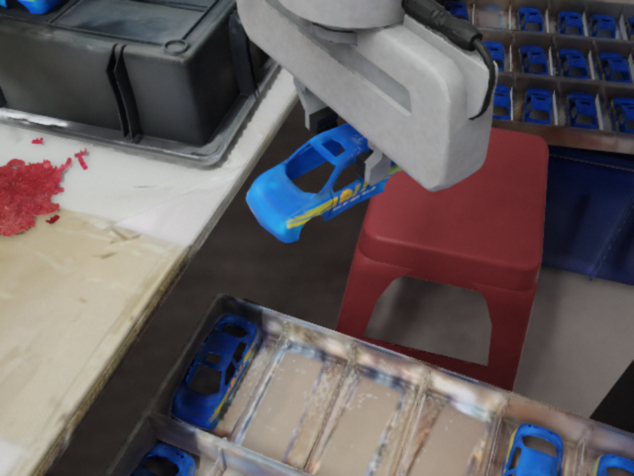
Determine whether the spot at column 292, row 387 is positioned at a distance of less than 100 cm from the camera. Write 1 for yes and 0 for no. 1
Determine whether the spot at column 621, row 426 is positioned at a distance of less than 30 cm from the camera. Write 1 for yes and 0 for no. 0
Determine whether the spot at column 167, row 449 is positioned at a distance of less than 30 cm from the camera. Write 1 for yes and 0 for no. 0
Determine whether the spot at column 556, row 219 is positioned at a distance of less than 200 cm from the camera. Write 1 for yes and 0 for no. 1
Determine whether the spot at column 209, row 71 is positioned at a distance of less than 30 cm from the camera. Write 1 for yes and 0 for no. 0
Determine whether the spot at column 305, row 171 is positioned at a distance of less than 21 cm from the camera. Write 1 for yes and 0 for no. 0
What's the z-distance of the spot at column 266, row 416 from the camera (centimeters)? 65.1
